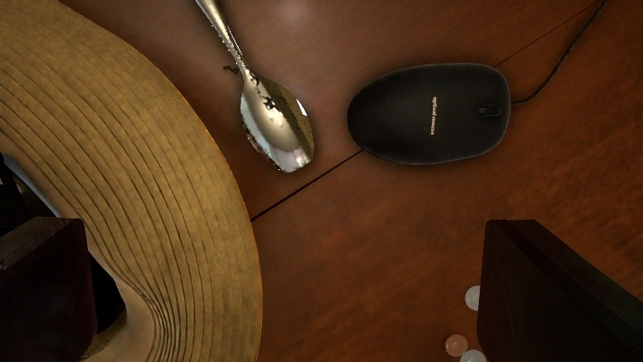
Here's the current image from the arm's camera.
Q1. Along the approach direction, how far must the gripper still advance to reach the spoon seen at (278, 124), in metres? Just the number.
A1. 0.237

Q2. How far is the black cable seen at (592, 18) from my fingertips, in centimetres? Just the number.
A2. 32.2

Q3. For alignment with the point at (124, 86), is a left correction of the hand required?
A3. Yes.

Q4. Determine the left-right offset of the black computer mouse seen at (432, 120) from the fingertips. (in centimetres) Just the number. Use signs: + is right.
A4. +7.4

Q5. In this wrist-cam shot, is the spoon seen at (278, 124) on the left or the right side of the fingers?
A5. left

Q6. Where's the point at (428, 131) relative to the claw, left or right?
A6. right

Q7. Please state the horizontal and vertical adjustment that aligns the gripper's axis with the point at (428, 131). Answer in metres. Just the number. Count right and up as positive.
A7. +0.071, -0.013

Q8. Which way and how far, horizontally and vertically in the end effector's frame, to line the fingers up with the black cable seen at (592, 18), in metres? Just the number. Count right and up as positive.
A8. +0.184, +0.055

